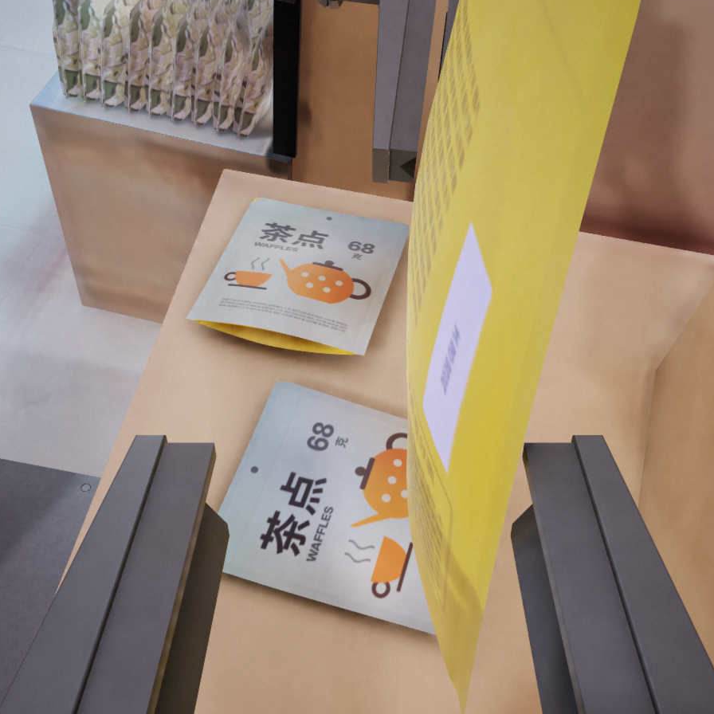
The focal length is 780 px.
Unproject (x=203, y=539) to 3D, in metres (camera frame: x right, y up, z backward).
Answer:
(-0.024, -0.029, -0.123)

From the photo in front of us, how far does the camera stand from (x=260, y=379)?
63.4cm

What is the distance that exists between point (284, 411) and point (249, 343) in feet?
0.292

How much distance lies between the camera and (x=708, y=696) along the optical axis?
0.084 m

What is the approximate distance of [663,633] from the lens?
0.090 m

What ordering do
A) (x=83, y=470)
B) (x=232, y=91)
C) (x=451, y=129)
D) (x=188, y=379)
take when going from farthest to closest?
1. (x=83, y=470)
2. (x=232, y=91)
3. (x=188, y=379)
4. (x=451, y=129)

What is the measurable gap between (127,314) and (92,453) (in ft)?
1.018

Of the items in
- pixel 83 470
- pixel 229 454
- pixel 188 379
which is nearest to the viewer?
pixel 229 454

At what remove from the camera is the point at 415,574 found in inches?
20.43

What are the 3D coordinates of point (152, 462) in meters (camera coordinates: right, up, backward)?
(-0.030, -0.016, -0.115)

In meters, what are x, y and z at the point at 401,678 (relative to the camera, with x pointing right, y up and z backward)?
(0.028, -0.207, -0.498)

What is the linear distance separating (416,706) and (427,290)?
1.338 ft

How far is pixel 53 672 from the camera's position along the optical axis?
0.288 feet

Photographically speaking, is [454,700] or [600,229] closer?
[454,700]

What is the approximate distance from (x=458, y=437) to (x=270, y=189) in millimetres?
675

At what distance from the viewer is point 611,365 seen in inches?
26.83

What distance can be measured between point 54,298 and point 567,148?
1.575 metres

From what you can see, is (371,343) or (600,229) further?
(600,229)

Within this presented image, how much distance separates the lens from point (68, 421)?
53.68 inches

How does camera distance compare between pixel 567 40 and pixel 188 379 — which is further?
pixel 188 379

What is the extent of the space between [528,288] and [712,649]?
35.6 cm

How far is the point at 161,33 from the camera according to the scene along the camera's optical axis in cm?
109.8

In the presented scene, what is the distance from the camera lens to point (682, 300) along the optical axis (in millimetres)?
742
